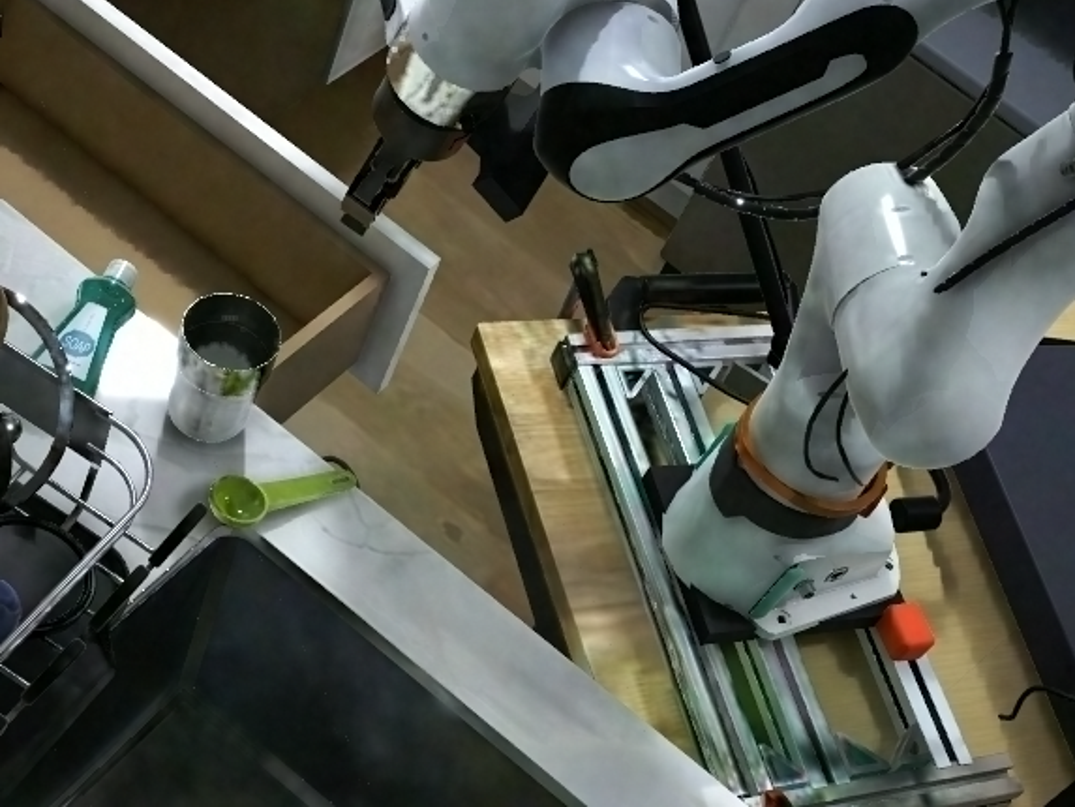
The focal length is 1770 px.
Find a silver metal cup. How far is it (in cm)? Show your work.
Pixel: (207, 365)
Opposite edges: (183, 431), (251, 298)
Size in the image = sqrt((251 - 183)**2 + (431 - 298)**2) = 149 px
Physical size ~ 10.7 cm
Depth = focal length * physical size / size in the image = 1770 * 10.7 / 149 = 127.1 cm
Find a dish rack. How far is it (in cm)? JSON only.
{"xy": [74, 674], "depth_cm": 111.9}
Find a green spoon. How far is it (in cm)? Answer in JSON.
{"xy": [226, 500], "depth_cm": 123.8}
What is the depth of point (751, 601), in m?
1.493
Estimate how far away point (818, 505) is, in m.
1.399
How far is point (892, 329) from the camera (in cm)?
124.1
